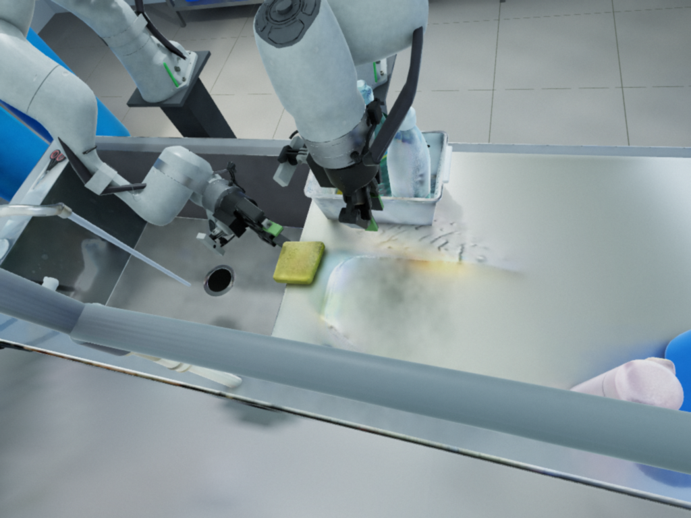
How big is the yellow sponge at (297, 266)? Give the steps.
True size ≈ 9.3 cm
Edge pixels: (292, 283), (305, 241)
Size in pixels = √((305 − 292)² + (283 − 241)²) = 44 px
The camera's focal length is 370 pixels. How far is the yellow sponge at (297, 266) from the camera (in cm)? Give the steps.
Depth = focal length × true size ÷ size in pixels = 370 × 9.3 ÷ 44 = 78.2 cm
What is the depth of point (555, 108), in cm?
195.1
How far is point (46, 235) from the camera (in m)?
1.078
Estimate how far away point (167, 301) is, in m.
1.239
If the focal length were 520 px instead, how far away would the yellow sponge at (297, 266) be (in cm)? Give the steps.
Depth = focal length × true size ÷ size in pixels = 520 × 9.3 ÷ 44 = 109.9 cm
